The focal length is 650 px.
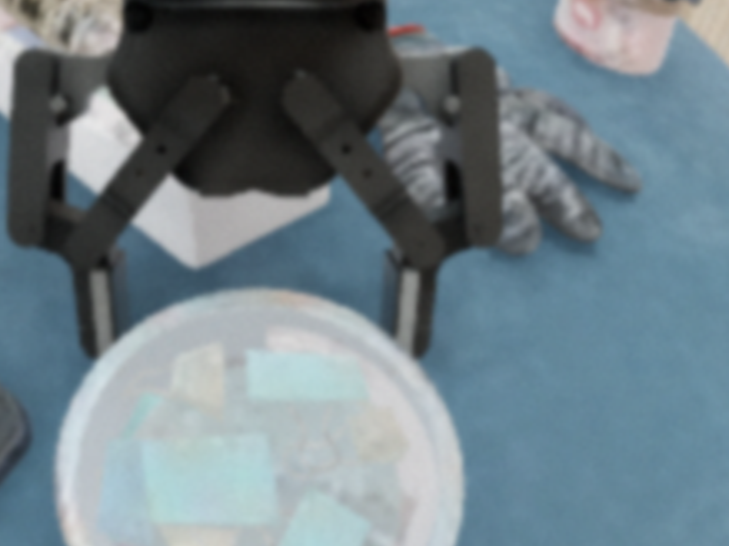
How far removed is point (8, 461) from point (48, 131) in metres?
0.114

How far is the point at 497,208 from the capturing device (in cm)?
19.2

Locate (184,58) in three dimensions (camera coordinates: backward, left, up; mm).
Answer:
(-165, 47, 59)

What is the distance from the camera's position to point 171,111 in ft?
0.528

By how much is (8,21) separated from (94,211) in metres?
0.195

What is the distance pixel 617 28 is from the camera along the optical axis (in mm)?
386

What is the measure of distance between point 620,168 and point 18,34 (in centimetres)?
31.5

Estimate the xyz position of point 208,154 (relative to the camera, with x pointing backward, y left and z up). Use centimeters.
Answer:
(-17.5, 4.3, 3.3)

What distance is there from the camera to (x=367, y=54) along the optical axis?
0.172 m

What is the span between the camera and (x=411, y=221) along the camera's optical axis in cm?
18.9

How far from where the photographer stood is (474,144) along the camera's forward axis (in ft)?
0.604

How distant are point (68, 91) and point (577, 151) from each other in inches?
9.70

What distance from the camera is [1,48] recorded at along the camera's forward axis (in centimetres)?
27.1

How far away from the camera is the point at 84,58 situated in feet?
0.543
